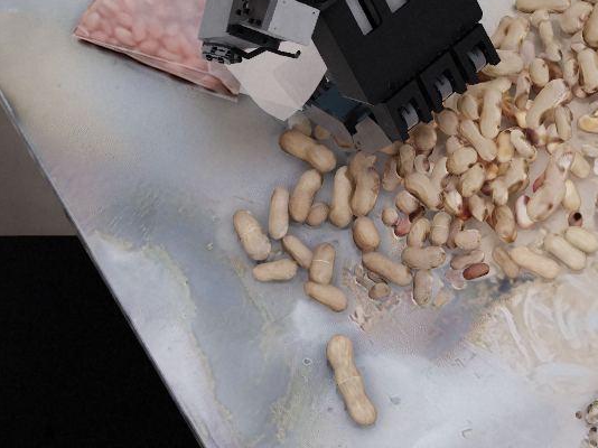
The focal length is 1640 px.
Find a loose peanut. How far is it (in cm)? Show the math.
Position in the image: (329, 296)
Edges: (305, 282), (346, 306)
Size in the image = √((346 - 305)² + (306 - 282)²) = 48 px
Real size ≈ 3.3 cm
Distance = focal length · real size / size in the image = 1640 · 3.3 / 48 = 112.8 cm
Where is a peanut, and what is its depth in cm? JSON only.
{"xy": [544, 34], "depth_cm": 118.5}
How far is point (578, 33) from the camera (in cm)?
119.9
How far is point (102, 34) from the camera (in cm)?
118.5
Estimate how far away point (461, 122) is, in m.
1.137
